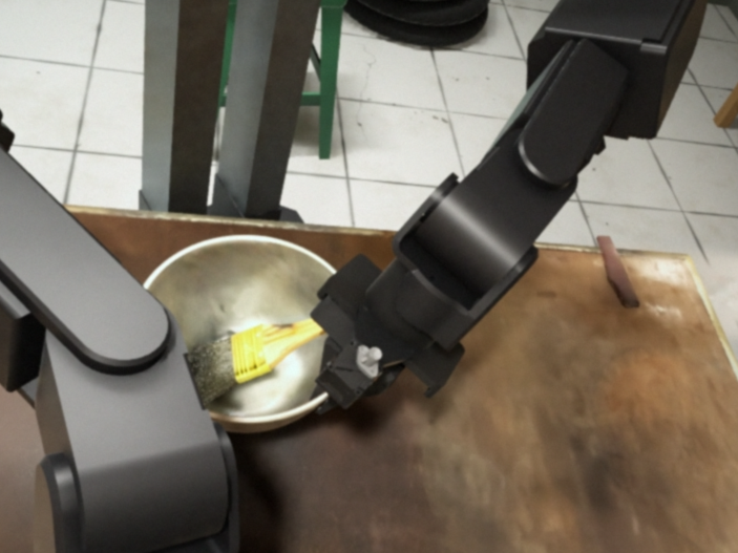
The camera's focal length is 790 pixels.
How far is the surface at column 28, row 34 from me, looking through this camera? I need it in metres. 1.99
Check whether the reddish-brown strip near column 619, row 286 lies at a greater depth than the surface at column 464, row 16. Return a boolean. false
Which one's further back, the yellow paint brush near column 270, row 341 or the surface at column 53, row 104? surface at column 53, row 104
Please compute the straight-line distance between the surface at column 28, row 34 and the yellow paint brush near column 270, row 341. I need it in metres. 1.71
